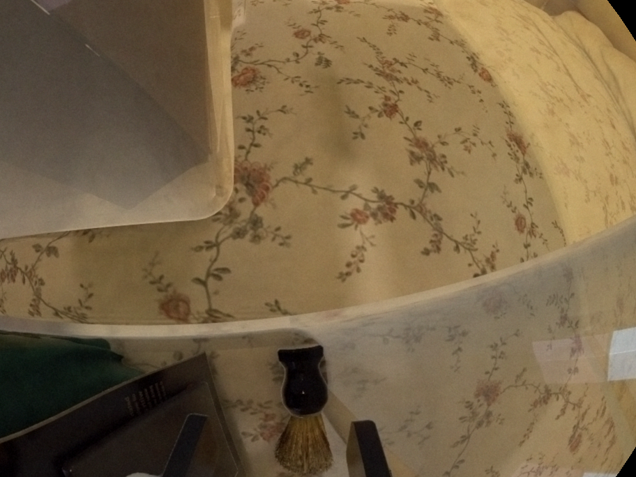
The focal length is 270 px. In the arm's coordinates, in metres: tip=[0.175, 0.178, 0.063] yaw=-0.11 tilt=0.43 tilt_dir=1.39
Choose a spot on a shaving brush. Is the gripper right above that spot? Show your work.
Shaving brush: at (306, 360)
Going straight down, the gripper lands at: (284, 364)
Gap right in the image: about 0.015 m
Gap up in the image: about 0.006 m
Image right, in the arm's axes = (cos(yaw), sin(yaw)) = (cos(-0.11), sin(-0.11)) = (0.994, -0.110)
Image up, in the arm's axes = (-sin(yaw), cos(yaw)) = (0.110, 0.994)
Move = gap right * image right + gap up * image up = 0.015 * (0.994, -0.110) + 0.006 * (0.110, 0.994) = (0.016, 0.004) m
New position = tip + move = (0.175, 0.178) + (0.016, 0.004) = (0.191, 0.182) m
Length of the move = sqrt(0.016^2 + 0.004^2) = 0.016 m
Lined up (within 0.02 m)? 0.016 < 0.02, so yes
